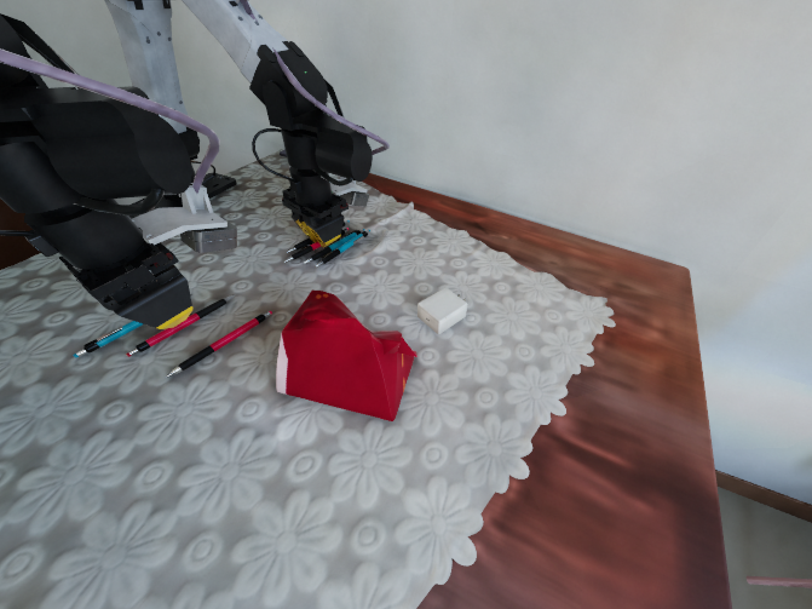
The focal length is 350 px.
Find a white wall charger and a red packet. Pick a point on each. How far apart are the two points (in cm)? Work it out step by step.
White wall charger: pixel (445, 316), depth: about 50.8 cm
Red packet: pixel (370, 385), depth: about 40.7 cm
Difference in the image plane: about 11.2 cm
Depth difference = 50.8 - 40.7 = 10.1 cm
Straight-line distance = sqrt(difference in the image plane^2 + depth difference^2) = sqrt(11.2^2 + 10.1^2) = 15.1 cm
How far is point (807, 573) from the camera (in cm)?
100.7
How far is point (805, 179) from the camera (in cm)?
58.3
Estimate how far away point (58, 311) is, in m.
0.485
